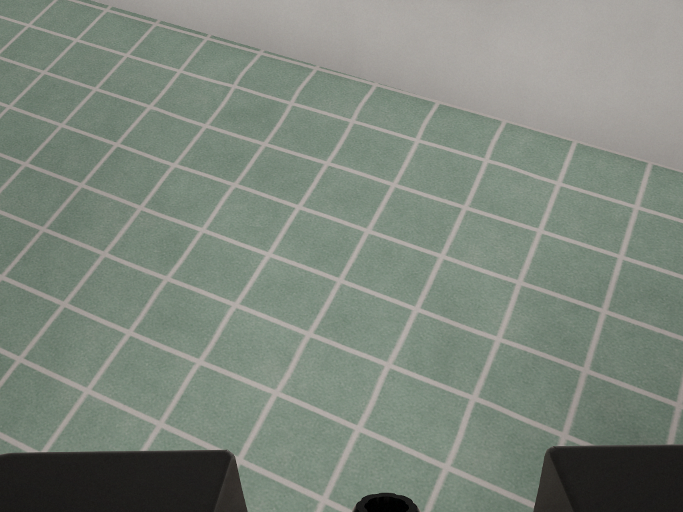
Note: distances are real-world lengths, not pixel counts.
The spot at (319,9) and the spot at (6,365) sit about 291 millimeters from each other.
The spot at (326,262) and the spot at (395,10) sit about 165 millimeters from each other.
The spot at (160,8) and the spot at (39,225) sit about 202 millimeters from each other.
Relative to the camera, the spot at (319,9) sits at a depth of 475 millimeters.
The camera sees the spot at (160,8) at a depth of 545 millimeters.
The depth of the spot at (326,262) is 419 millimeters.
